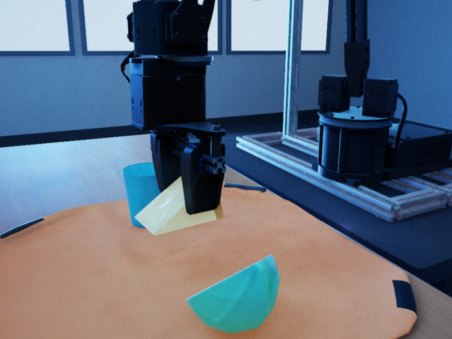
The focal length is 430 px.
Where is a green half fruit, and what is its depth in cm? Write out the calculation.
Pixel: (250, 300)
Edges: (203, 323), (279, 283)
Apparent size = sqrt((279 - 203)^2 + (323 - 283)^2) = 86 px
Actual size ≈ 4.9 cm
Distance from the camera = focal length * actual size / apparent size = 430 * 4.9 / 86 = 24.5 cm
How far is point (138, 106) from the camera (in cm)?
28.6
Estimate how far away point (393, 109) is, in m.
0.54
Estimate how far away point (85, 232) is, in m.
0.38
